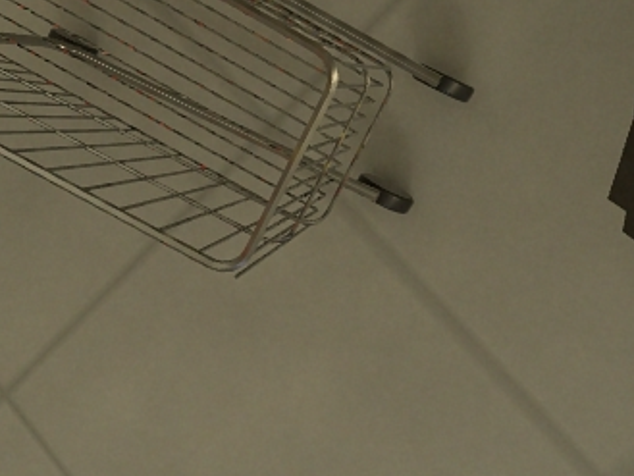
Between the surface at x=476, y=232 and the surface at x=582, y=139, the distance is 0.2 metres.
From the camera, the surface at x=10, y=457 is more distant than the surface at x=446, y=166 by 0.3 metres.
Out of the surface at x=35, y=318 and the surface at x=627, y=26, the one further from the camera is the surface at x=35, y=318.
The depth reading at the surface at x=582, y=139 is 1.4 metres.
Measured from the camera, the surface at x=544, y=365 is 1.5 metres away.
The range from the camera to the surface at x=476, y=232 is 1.5 metres.
